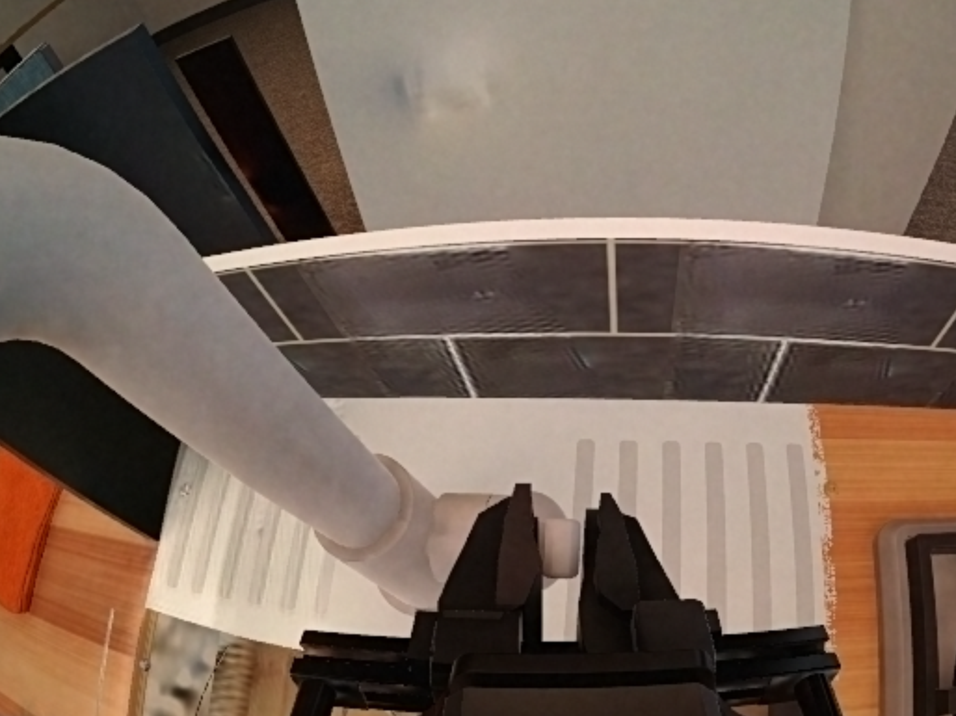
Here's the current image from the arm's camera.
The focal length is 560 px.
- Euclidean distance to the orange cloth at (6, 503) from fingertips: 39.9cm
